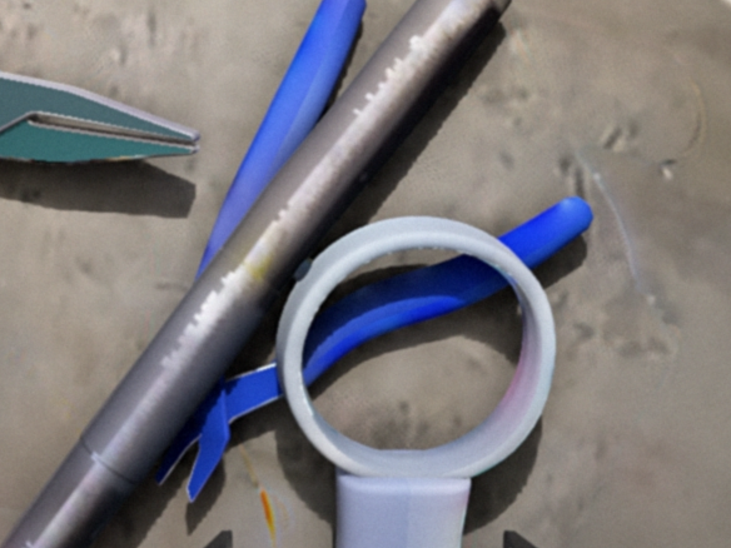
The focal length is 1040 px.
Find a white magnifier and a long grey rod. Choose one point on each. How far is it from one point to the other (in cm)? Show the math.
White magnifier: at (371, 364), depth ≈ 23.6 cm
Long grey rod: at (341, 155), depth ≈ 23.0 cm
Gap in the image plane ≈ 4.8 cm
Depth gap = 23.6 - 23.0 = 0.6 cm
Total distance = √(gap in the image plane² + depth gap²) = √(4.8² + 0.6²) = 4.8 cm
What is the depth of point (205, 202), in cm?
25.0
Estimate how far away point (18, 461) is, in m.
0.25
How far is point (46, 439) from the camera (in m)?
0.25
